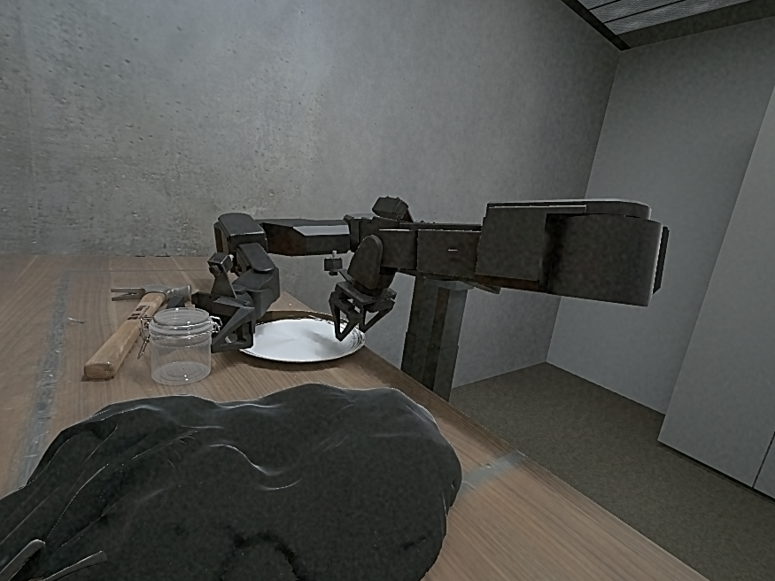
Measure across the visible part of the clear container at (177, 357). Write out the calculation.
True size ≈ 11.2 cm
Opposite edges: (176, 385), (181, 307)
Apparent size = √((181 - 176)² + (385 - 307)²) = 78 px
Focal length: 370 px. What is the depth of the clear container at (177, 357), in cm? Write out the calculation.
Distance = focal length · true size / apparent size = 370 · 11.2 / 78 = 53.1 cm
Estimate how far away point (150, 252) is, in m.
1.26
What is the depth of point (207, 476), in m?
0.28
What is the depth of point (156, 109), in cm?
116.9
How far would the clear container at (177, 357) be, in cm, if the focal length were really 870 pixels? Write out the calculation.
Distance = focal length · true size / apparent size = 870 · 11.2 / 78 = 124.9 cm
